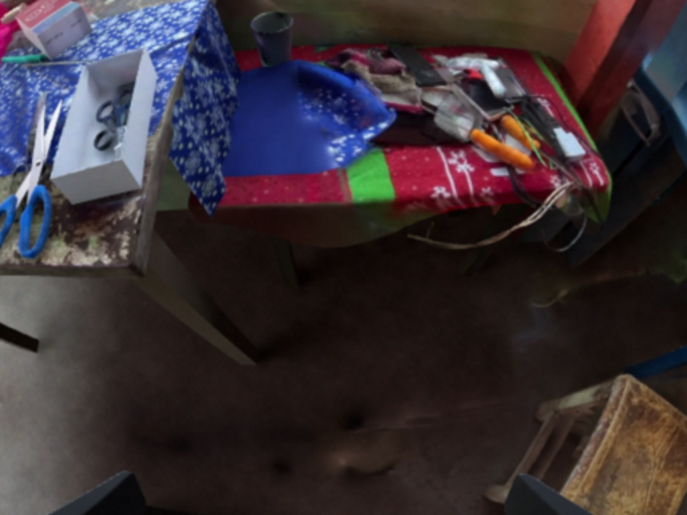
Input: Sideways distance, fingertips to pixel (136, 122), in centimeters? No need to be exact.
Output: I'd say 20 centimeters left.
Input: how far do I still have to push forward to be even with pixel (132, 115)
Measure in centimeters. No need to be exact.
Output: 31 centimeters along the approach axis.
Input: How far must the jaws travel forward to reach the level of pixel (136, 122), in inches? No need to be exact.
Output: Roughly 13 inches.
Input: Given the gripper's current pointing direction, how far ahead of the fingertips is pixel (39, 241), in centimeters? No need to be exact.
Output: Around 25 centimeters to go.
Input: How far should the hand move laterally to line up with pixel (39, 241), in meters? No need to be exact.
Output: Best guess: 0.30 meters left.
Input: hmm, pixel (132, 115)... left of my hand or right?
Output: Pixel (132, 115)? left.
